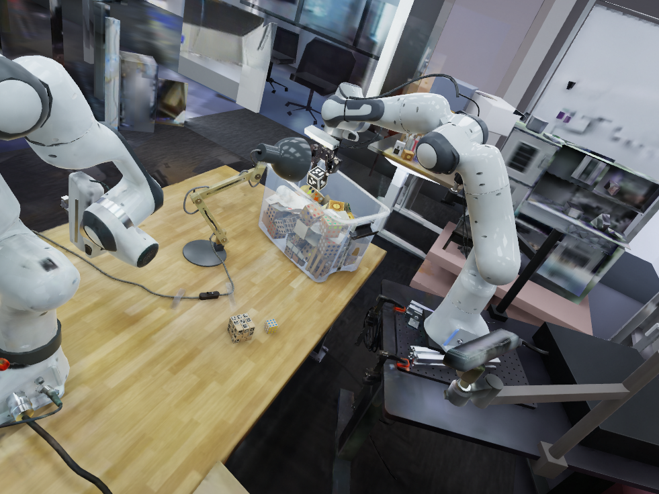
Question: Do you think the spot at (62, 121) or the puzzle cube at (245, 329) is closer to the camera?
Answer: the spot at (62, 121)

Question: Do you think the desk lamp at (281, 156) or the spot at (412, 117) is closer to the camera?
Answer: the spot at (412, 117)

Question: Do you think the spot at (399, 314) or the spot at (414, 266) is closer to the camera?
Answer: the spot at (399, 314)

Question: Do you think the spot at (398, 110) or the spot at (197, 245) is closer to the camera?
Answer: the spot at (398, 110)

Question: how far is it the puzzle cube at (245, 329) to the desk lamp at (281, 156)
(Unit: m) Roughly is fine.
Answer: 0.6 m

